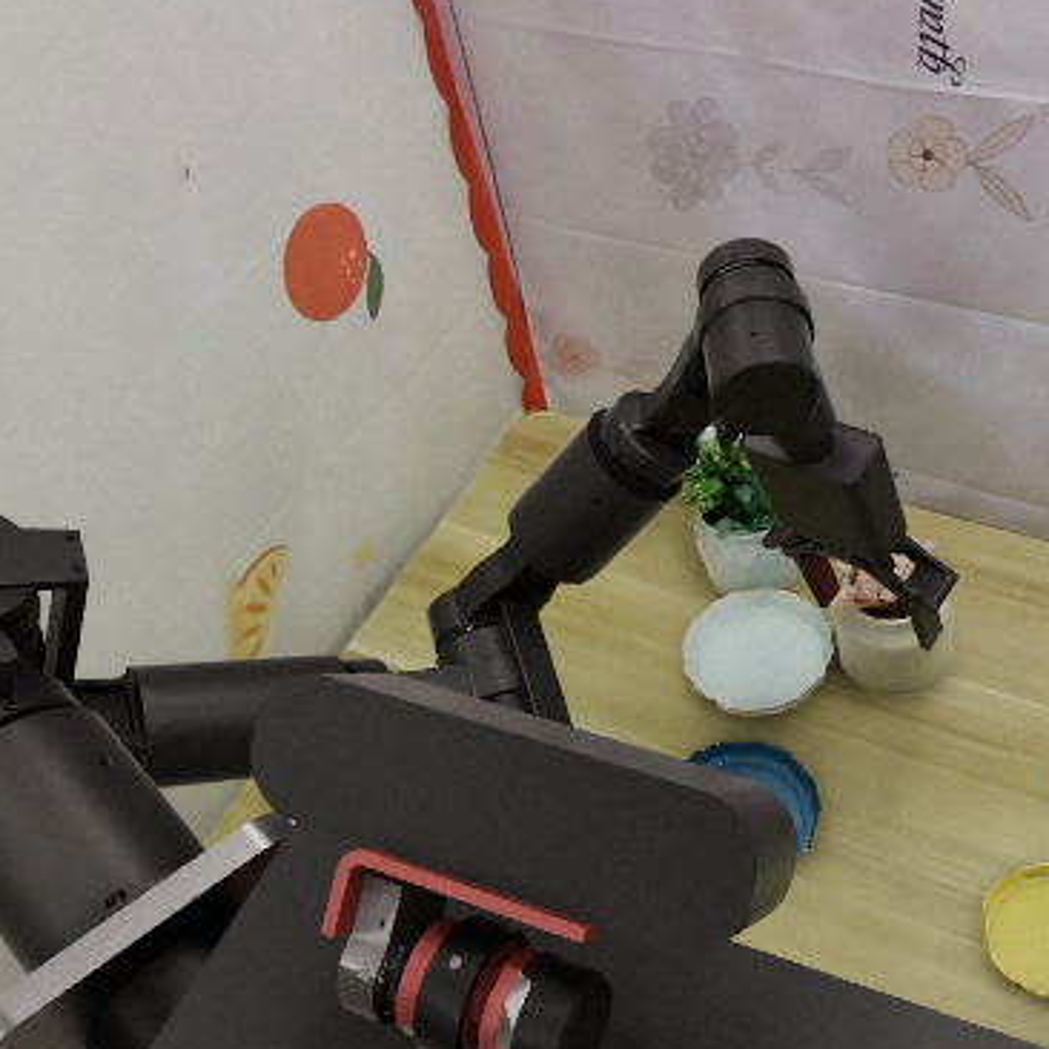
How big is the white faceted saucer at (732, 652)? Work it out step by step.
True size ≈ 13.8 cm
Opposite edges: (682, 661), (830, 643)
Size in the image = √((830 − 682)² + (661 − 643)²) = 149 px
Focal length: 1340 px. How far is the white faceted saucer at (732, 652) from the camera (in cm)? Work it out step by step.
Depth = focal length × true size ÷ size in the image = 1340 × 13.8 ÷ 149 = 124.1 cm
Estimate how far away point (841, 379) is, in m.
1.272
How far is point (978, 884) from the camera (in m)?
1.078
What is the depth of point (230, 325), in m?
1.044
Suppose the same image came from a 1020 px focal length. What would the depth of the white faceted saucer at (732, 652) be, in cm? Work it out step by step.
Depth = focal length × true size ÷ size in the image = 1020 × 13.8 ÷ 149 = 94.5 cm
